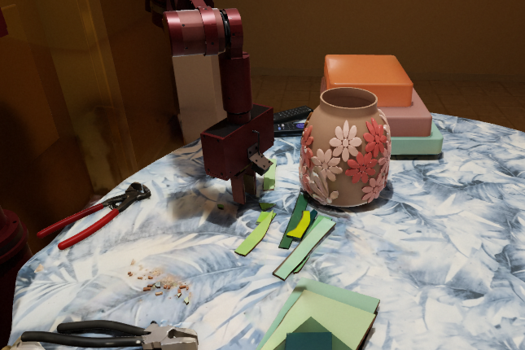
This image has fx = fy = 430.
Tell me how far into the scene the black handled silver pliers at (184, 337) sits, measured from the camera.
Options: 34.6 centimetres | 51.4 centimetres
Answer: 51.4 centimetres
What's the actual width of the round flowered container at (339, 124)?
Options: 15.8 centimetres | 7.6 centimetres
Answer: 15.8 centimetres
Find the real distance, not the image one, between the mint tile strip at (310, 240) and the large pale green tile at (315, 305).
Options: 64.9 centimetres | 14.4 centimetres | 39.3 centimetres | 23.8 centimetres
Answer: 14.4 centimetres
